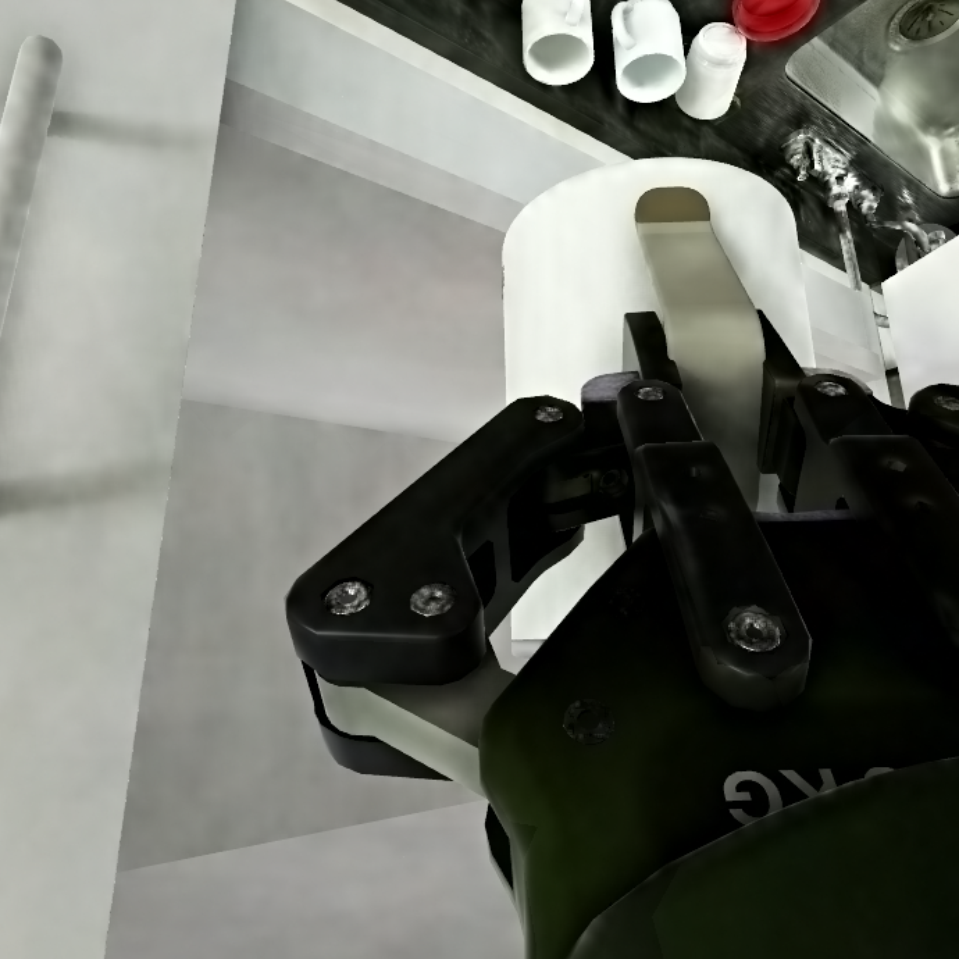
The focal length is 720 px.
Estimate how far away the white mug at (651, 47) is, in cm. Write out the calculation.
Real size ≈ 7.6 cm
Edges: (614, 51), (682, 44)
Apparent size = √((682 - 614)² + (51 - 44)²) = 68 px
Distance from the camera = focal length · real size / apparent size = 720 · 7.6 / 68 = 80.5 cm
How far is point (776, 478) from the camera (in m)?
0.17
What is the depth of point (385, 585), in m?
0.09
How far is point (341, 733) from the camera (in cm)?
9.1
